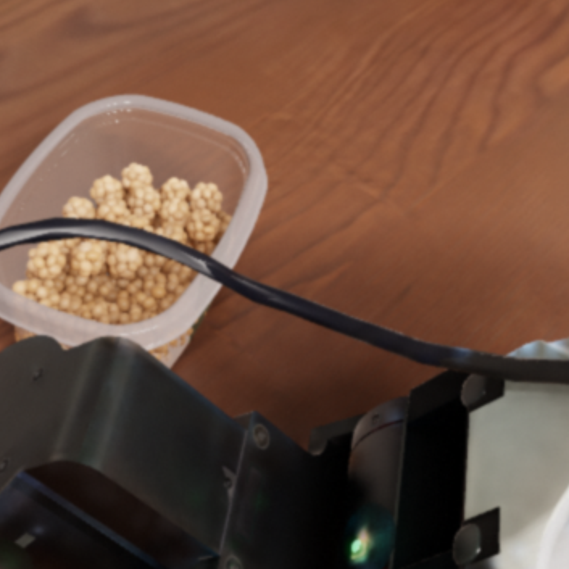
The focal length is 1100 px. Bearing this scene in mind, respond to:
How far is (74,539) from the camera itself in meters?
0.269

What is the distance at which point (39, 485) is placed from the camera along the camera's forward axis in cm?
26.0

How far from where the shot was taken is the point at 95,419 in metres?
0.255

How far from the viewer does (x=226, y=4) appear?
787 millimetres

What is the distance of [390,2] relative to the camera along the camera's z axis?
0.803 m

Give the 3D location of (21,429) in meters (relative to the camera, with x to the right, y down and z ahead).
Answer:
(-0.064, 0.035, 0.268)

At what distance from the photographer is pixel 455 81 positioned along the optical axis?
752 mm

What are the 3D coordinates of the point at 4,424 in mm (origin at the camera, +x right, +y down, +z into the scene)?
(-70, 35, 275)

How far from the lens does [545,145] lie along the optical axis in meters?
0.717

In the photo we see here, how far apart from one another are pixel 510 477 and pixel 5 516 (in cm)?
11.6

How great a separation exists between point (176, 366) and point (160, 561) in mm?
309

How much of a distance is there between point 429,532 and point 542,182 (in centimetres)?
46.7

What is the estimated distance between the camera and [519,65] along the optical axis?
76.8 centimetres

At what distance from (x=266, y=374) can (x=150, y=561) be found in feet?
1.015

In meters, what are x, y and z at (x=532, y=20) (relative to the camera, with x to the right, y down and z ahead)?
(0.182, -0.194, 0.802)

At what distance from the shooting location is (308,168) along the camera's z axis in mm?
688
